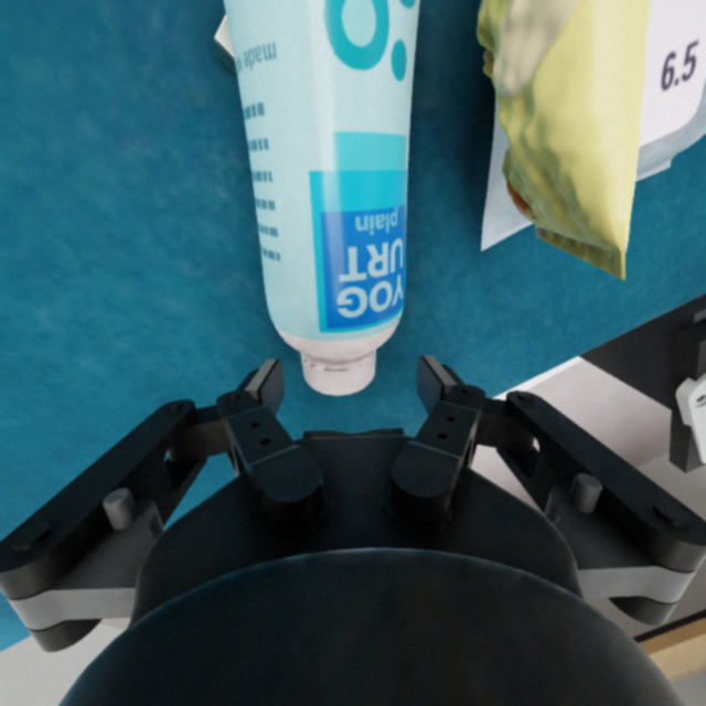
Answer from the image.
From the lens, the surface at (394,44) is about 3.1 inches away.
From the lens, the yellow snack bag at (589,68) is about 2.4 inches away.
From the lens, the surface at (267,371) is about 5.1 inches away.
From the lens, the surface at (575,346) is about 8.8 inches away.
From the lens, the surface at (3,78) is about 4.4 inches away.
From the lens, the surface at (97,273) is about 5.8 inches away.
